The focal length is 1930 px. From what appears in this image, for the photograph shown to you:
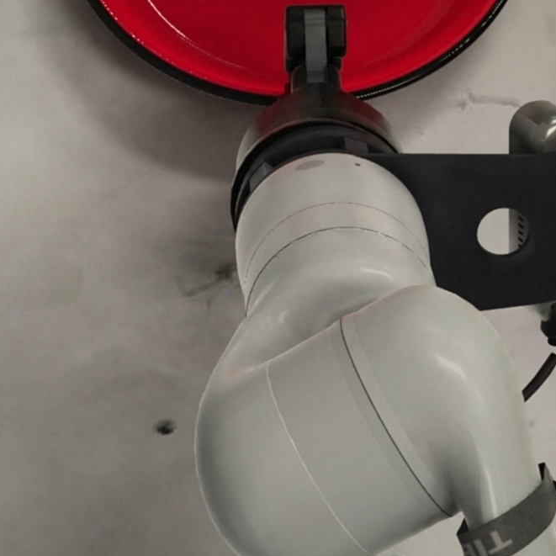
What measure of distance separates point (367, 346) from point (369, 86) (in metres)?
0.39

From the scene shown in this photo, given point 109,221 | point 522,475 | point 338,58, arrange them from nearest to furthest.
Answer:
point 522,475
point 338,58
point 109,221

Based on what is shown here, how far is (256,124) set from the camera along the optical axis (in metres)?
0.83

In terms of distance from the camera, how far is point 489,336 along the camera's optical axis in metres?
0.59

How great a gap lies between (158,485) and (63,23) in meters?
0.26

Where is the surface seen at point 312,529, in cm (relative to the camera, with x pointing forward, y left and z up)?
(57.7, -1.0, -7.5)

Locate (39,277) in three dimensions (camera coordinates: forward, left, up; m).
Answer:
(0.962, 0.119, 0.000)

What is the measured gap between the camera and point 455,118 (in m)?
0.99

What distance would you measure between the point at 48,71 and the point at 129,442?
206 millimetres

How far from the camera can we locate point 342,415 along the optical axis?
572 mm

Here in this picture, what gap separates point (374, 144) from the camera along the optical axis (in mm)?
778

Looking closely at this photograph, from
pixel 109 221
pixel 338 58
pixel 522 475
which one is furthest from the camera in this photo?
pixel 109 221

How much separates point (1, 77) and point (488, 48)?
254 mm

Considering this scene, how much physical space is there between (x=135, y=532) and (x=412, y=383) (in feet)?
1.23

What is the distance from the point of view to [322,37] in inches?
33.78

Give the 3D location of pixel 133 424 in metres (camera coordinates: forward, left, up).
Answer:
(0.935, 0.070, -0.071)

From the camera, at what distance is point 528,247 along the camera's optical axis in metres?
0.77

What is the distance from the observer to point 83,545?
91.4 cm

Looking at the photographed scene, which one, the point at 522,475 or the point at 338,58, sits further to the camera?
the point at 338,58

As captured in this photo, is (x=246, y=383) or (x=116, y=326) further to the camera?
(x=116, y=326)

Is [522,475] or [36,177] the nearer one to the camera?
[522,475]

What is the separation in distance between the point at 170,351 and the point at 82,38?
7.07 inches

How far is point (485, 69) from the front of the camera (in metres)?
1.00
